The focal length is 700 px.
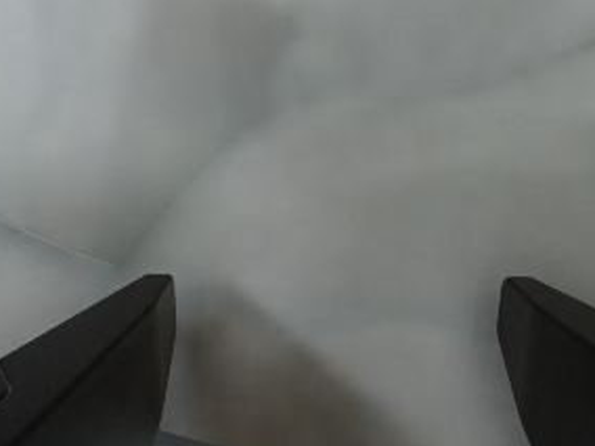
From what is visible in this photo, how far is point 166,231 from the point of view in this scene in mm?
122

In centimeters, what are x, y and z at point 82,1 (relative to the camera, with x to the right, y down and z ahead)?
(-3.8, -4.0, 12.3)

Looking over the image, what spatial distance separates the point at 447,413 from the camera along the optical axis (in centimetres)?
11.1

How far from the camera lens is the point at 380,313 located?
0.381ft

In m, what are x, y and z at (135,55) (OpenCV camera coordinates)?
(-0.029, -0.030, 0.124)

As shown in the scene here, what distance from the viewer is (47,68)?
0.396ft

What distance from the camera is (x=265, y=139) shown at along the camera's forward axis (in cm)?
12.7

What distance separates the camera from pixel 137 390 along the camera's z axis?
0.293 feet

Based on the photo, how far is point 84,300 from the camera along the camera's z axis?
119mm

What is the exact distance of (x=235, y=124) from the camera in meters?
0.128

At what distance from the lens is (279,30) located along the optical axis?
130mm

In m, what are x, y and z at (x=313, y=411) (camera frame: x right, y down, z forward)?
(0.002, 0.029, 0.111)
